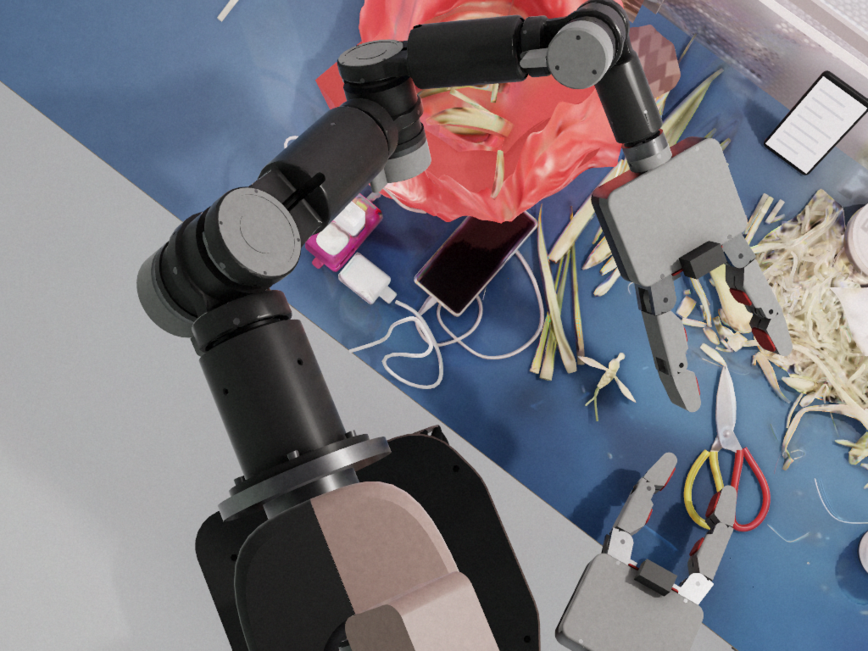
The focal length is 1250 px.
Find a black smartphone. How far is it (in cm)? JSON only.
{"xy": [474, 253], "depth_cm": 164.8}
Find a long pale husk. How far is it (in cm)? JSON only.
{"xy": [565, 348], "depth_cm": 163.5}
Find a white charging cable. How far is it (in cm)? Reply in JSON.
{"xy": [534, 280], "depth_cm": 165.6}
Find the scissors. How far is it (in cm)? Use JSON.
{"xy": [733, 444], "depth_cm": 162.8}
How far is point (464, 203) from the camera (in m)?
1.562
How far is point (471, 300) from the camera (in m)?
1.637
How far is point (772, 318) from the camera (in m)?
1.393
